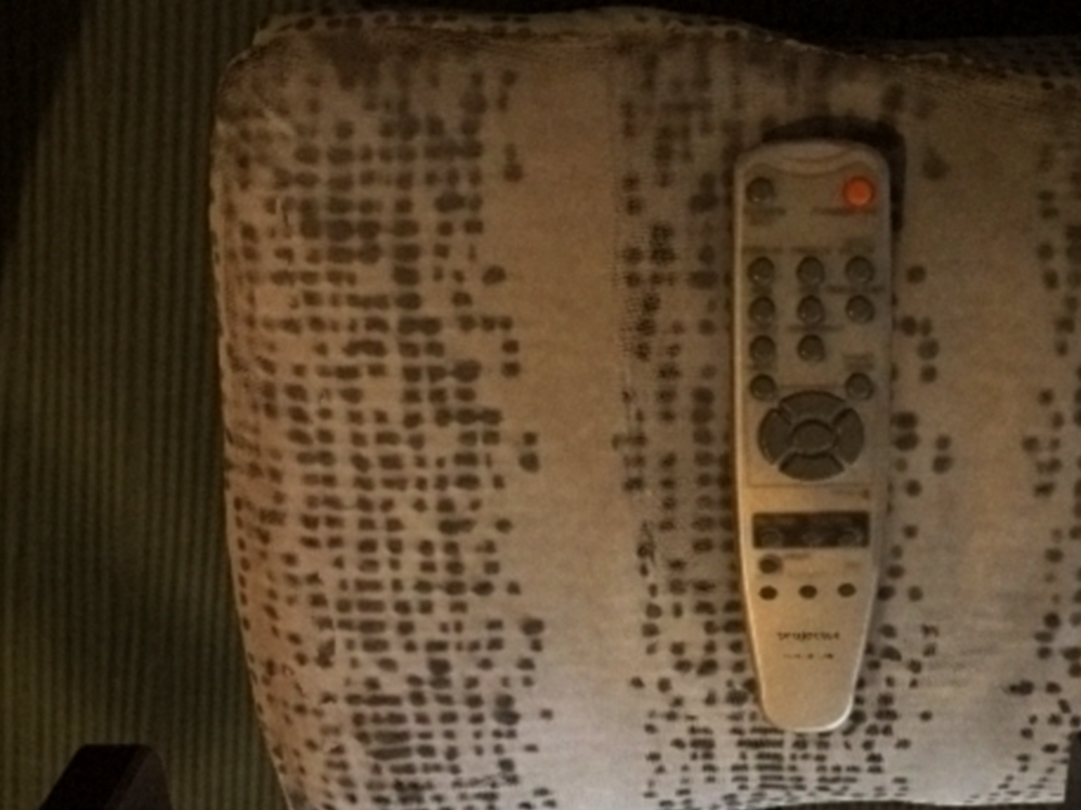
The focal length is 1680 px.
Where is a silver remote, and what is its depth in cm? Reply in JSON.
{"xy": [784, 428], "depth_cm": 47.6}
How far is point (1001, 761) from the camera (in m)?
0.55
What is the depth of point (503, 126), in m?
0.47
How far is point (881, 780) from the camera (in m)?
0.56
